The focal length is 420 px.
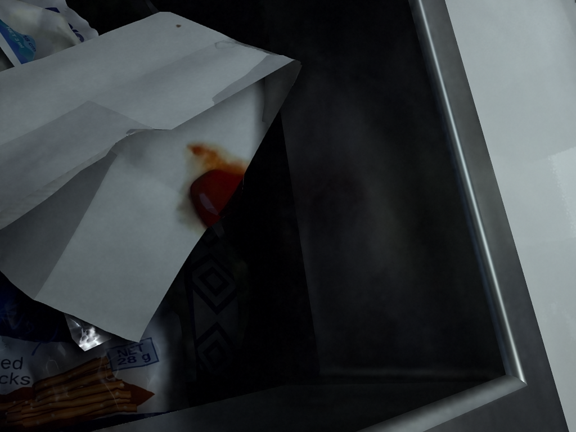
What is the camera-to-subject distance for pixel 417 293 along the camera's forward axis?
0.424 ft

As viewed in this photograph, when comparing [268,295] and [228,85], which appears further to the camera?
[268,295]

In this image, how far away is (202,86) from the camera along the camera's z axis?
152 mm

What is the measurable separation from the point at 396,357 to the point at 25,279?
15.1cm

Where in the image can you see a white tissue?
(94, 115)

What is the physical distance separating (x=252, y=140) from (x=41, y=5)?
167 mm

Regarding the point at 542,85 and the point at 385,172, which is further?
the point at 542,85

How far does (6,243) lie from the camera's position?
0.593ft

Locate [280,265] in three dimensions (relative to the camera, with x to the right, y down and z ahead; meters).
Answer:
(-0.007, 0.052, 0.439)

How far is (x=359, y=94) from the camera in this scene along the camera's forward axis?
152mm

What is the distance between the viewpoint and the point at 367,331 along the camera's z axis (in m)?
0.14

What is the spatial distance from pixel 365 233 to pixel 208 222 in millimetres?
70

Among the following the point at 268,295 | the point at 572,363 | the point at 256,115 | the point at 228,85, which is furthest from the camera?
the point at 268,295

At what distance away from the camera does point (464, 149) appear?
0.12 metres

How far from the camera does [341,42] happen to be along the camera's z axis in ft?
0.53

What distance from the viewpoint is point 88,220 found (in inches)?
6.76

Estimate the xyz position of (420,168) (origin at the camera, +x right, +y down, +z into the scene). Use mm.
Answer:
(41, -15, 130)

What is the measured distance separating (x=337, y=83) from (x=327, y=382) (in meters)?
0.11
